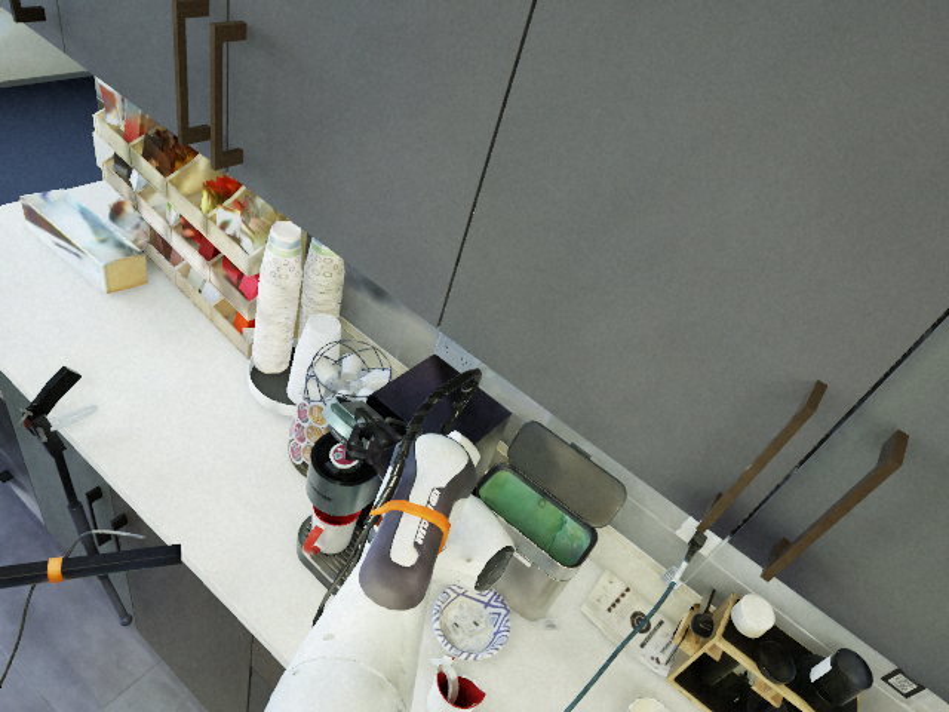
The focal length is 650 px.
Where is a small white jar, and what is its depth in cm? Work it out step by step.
Pixel: (755, 623)
Opposite edges: (738, 630), (766, 602)
Apparent span = √((766 - 738)² + (630 - 602)²) = 40 px
Real span ≈ 7.2 cm
Depth = focal length · real span / apparent span = 650 · 7.2 / 40 = 117.0 cm
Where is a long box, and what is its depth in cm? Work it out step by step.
Pixel: (58, 208)
Opposite edges: (29, 194), (139, 286)
Apparent span = √((139 - 29)² + (286 - 194)²) = 143 px
Real span ≈ 37.9 cm
Depth = focal length · real span / apparent span = 650 · 37.9 / 143 = 172.3 cm
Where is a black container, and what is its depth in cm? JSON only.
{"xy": [825, 683], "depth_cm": 110.2}
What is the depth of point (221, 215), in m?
1.441
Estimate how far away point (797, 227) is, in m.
0.592
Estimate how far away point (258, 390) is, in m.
1.481
